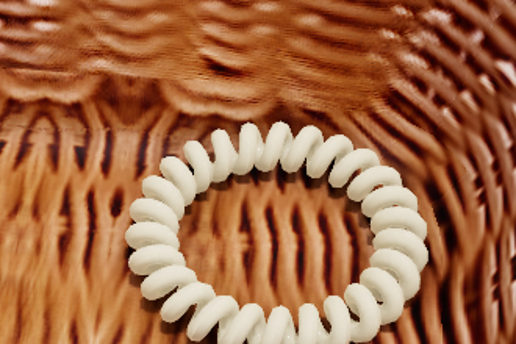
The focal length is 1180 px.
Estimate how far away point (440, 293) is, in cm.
22.1
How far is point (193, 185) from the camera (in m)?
0.230
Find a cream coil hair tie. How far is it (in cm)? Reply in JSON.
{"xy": [150, 221], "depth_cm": 23.1}
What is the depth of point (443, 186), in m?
0.234
